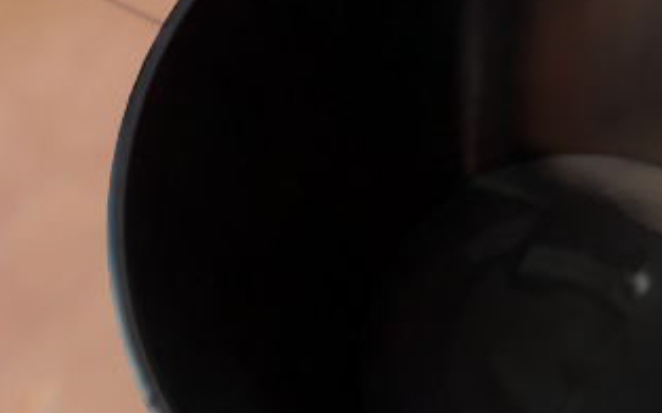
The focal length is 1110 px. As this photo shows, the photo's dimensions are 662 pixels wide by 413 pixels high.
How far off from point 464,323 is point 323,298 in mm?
88

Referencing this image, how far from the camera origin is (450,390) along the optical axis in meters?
0.600

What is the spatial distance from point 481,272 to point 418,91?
120 millimetres

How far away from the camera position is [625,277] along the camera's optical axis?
0.602 metres

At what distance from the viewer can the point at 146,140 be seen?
41.7 cm

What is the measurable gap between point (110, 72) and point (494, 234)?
0.286m

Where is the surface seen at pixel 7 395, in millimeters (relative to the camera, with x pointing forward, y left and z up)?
(668, 196, -114)

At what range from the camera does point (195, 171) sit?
0.451m

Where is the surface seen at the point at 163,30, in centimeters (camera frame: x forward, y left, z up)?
(42.6, 6.4, 6.7)

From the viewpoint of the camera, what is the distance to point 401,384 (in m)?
0.608

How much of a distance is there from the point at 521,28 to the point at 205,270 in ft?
0.666

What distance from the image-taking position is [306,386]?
53.3cm

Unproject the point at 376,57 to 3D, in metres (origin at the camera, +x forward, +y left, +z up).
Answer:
(0.527, -0.021, 0.070)

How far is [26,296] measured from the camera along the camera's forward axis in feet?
2.268

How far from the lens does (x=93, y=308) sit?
2.220ft

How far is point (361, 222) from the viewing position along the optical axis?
1.962ft
